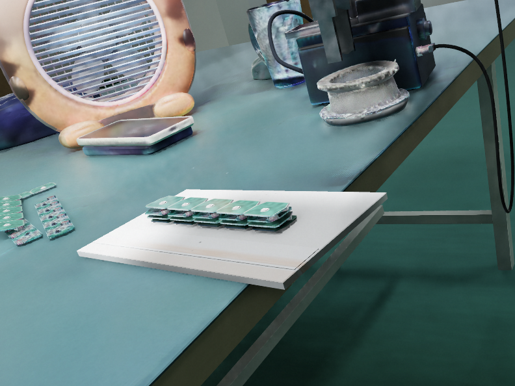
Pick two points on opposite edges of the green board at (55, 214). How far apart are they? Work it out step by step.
True size ≈ 2.5 cm
Edges: (41, 222), (64, 211)
Size in pixels = √((64 − 41)² + (222 − 211)²) = 25 px
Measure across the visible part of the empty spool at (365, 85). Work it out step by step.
True size ≈ 7.7 cm
Edges: (328, 95), (394, 79)
Size in pixels = √((394 − 328)² + (95 − 79)²) = 68 px
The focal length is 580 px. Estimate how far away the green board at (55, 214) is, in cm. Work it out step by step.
Depth = focal length × true size ÷ size in pixels = 580 × 2.5 ÷ 25 = 58.0 cm
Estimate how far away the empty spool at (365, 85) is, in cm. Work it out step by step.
Depth = focal length × true size ÷ size in pixels = 580 × 7.7 ÷ 68 = 65.7 cm
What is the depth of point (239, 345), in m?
1.67
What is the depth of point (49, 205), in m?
0.62
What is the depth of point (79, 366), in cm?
32.4
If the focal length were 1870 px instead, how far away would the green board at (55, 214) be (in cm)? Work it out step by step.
Depth = focal length × true size ÷ size in pixels = 1870 × 2.5 ÷ 25 = 187.0 cm
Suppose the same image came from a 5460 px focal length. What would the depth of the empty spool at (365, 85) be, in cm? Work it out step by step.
Depth = focal length × true size ÷ size in pixels = 5460 × 7.7 ÷ 68 = 618.3 cm
